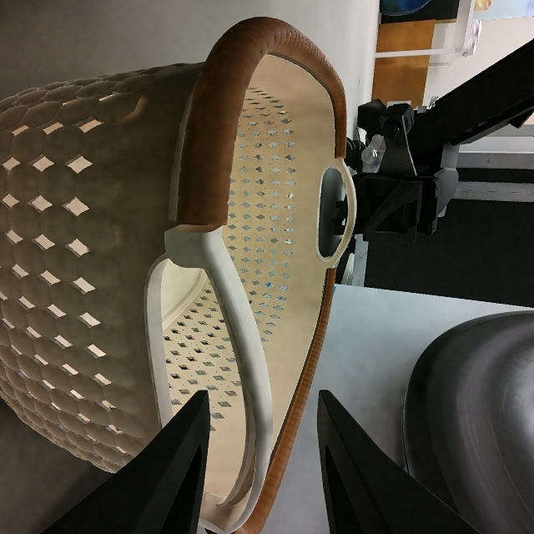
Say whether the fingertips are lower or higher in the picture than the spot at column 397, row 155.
lower
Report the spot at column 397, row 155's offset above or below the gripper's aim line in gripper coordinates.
up: 42 mm
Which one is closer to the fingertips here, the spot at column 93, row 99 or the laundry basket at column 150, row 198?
the laundry basket
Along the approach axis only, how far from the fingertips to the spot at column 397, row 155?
326 mm
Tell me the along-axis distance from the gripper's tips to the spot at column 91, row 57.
183 mm
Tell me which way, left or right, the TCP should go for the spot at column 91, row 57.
left
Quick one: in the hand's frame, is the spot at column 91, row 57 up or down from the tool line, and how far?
up: 117 mm
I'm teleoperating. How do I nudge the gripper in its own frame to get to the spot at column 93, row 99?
left: 56 mm, up: 86 mm, forward: 46 mm
